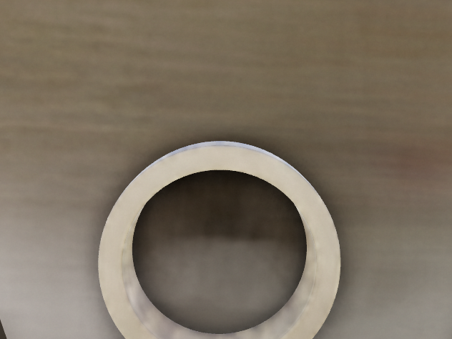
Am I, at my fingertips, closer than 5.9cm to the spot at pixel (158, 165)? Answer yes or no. yes
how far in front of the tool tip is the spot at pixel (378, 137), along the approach 1.6in
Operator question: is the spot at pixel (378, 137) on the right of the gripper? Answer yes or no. yes
